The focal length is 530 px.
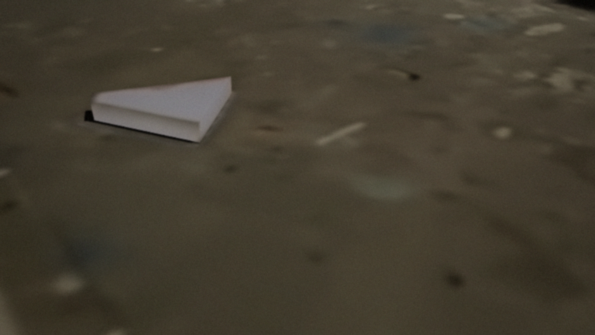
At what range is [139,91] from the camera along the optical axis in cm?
30.3

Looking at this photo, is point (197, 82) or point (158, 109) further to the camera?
point (197, 82)

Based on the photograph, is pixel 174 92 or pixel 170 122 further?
pixel 174 92

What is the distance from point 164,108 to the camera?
0.287 metres

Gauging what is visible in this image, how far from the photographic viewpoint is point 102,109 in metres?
0.293

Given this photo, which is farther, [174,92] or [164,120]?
[174,92]

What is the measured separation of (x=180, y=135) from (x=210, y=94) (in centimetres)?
3.2

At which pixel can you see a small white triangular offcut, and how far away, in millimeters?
(195,108), 287 millimeters

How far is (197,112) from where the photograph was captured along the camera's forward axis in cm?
28.3

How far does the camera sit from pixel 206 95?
11.76 inches

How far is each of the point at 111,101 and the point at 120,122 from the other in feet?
0.041

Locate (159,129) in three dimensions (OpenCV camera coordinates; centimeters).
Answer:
(-7.4, -2.0, 28.6)

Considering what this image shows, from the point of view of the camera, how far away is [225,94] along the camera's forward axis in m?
0.312

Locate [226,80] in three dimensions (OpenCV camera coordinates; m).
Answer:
(-0.042, -0.051, 0.314)

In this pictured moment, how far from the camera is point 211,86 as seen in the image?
12.12 inches

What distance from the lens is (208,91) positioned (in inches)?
11.90

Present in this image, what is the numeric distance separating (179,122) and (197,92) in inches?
1.20

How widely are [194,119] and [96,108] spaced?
5.9cm
